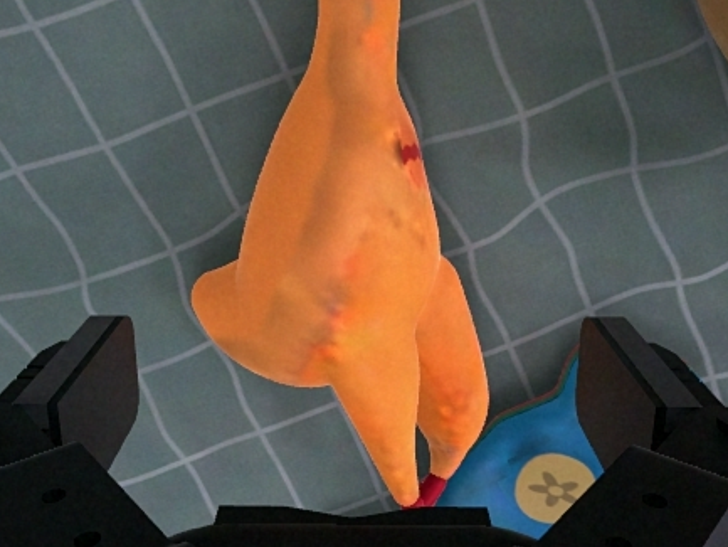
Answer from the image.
**Judging from the image, how far is the orange rubber chicken at (x=340, y=293) from pixel (x=268, y=234)? Give it in inches.**
1.3

**Judging from the image, how far is pixel (x=305, y=327) from pixel (x=120, y=376)? Give it in inches.**
5.1

**Judging from the image, how far is pixel (x=9, y=401) from pixel (x=382, y=399)? Give it in inches.**
6.7

**Judging from the image, how far is pixel (x=407, y=485) from pixel (x=402, y=534)? Give it in inches.**
8.6

